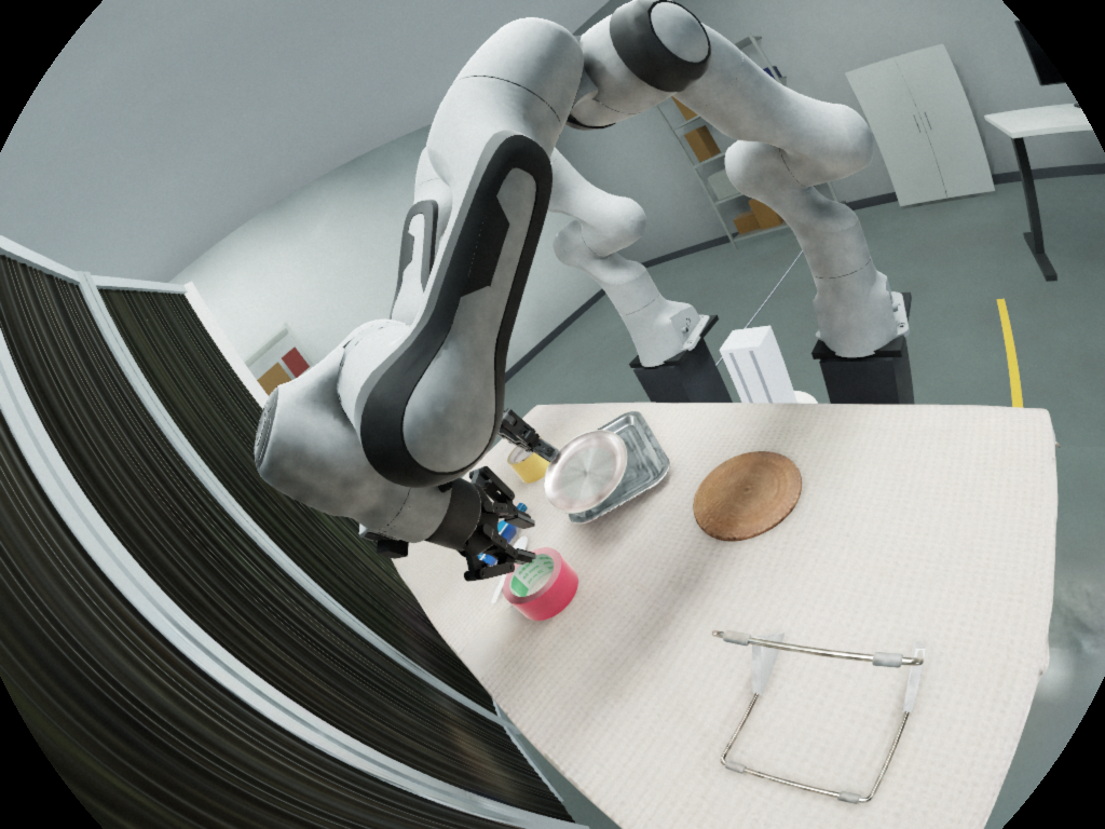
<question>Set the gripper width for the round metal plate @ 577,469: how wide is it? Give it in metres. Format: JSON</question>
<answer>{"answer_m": 0.142}</answer>
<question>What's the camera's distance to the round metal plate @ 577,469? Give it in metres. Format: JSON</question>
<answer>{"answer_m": 0.630}</answer>
